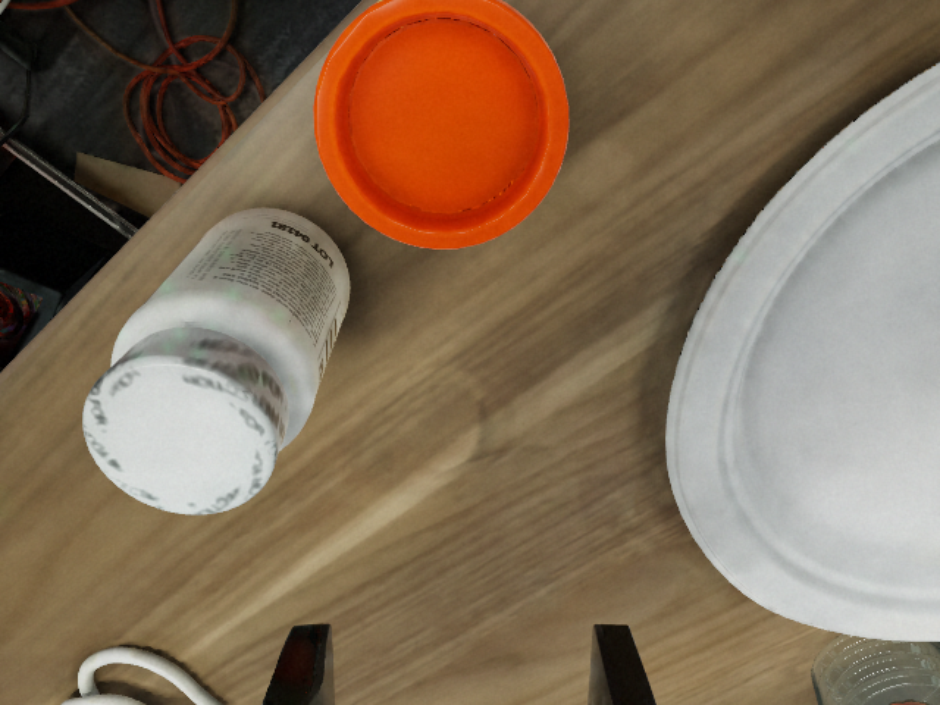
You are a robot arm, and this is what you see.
Sideways move to line up with the white rope seen at (88,667), please.
Answer: Left: 6.2 inches.
Please estimate the fingertips' distance from pixel (928,168).
Answer: 7.0 inches.
does pixel (507,611) fall within 5 inches of gripper tips
Return a boolean.
Answer: False
Which way and how far, horizontally and vertically, to line the fingers up with pixel (362,82)?
Answer: Left: 0.8 inches, up: 4.1 inches.
How far is the white rope seen at (88,667) from where the picture was taken?
Answer: 12.2 inches.
What distance along the pointing axis separates the jaws from pixel (362,82)?
Answer: 1.7 inches.
In the gripper's frame, what's the up/down move from the current aim to the white rope seen at (88,667)?
Answer: Down: 5.0 inches.
